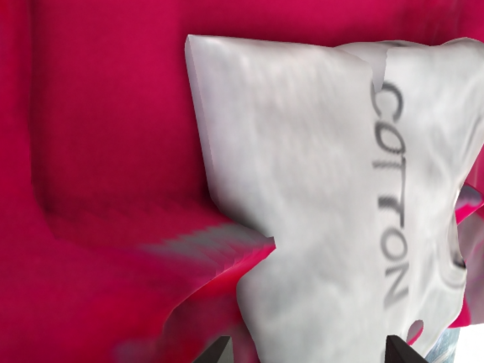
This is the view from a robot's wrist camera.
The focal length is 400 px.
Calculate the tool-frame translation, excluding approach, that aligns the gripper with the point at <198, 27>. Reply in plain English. The gripper should go 3.5 centimeters to the left and 8.5 centimeters up.
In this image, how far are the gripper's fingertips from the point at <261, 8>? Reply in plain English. roughly 11.9 centimeters
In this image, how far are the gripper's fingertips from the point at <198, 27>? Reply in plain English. roughly 10.3 centimeters
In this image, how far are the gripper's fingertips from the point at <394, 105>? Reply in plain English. roughly 16.3 centimeters
